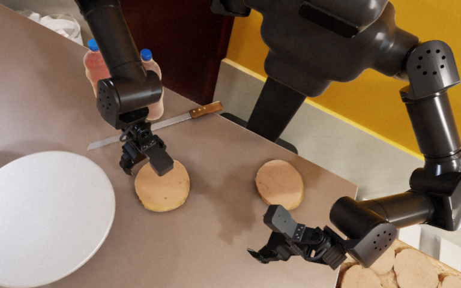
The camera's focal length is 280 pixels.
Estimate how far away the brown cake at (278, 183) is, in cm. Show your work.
Real size ≈ 16.5 cm
Endpoints: (255, 178), (303, 189)
Size in the image = √((303 - 255)² + (189 - 178)²) = 49 px
Distance = focal length · real size / size in the image = 280 · 16.5 / 49 = 94.3 cm
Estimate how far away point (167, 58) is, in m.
1.859
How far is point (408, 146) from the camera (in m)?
1.465
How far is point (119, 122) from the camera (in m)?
0.590
